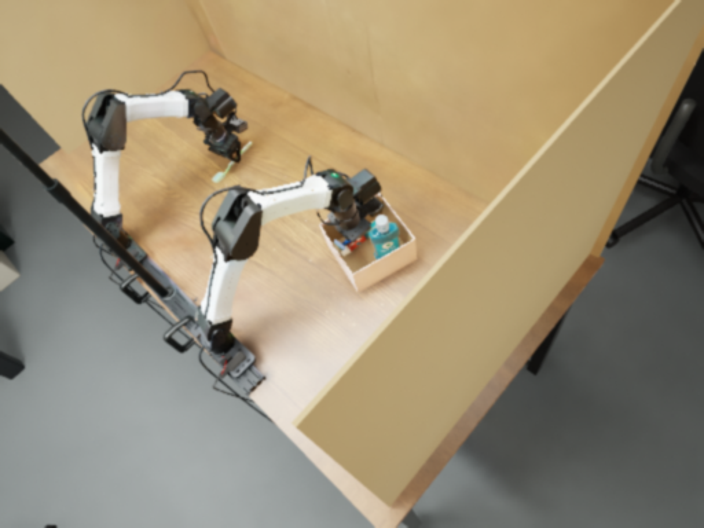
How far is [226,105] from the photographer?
4.744ft

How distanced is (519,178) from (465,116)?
0.796 metres

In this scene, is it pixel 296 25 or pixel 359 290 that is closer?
pixel 359 290

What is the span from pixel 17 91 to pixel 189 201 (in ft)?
2.139

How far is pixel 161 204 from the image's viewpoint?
1.586 m

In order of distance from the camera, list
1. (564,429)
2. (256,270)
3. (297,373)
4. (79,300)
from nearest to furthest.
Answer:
(297,373) → (256,270) → (564,429) → (79,300)

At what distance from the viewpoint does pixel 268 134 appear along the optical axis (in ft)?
5.473

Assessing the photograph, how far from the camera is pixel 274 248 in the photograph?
142.3 cm

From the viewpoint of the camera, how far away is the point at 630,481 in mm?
1622

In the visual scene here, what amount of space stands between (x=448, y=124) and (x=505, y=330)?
1.957ft

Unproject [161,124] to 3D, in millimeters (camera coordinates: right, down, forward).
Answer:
(-688, -504, 1787)

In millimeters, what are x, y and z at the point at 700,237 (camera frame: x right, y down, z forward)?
(1343, -103, 1906)

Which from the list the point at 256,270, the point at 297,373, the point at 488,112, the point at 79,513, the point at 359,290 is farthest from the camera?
the point at 79,513

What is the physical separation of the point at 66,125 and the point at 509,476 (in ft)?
6.420

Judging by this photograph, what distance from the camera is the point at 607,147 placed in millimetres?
670

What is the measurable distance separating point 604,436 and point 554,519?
0.329 m

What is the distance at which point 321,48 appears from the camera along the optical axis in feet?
4.647

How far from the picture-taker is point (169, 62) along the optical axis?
1.882m

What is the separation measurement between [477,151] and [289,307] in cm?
63.1

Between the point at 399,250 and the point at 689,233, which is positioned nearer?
the point at 399,250

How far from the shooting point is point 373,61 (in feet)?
4.213

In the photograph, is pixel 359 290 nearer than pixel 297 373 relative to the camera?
No

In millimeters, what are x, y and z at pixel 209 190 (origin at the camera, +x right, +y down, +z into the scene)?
(-455, -235, 1581)
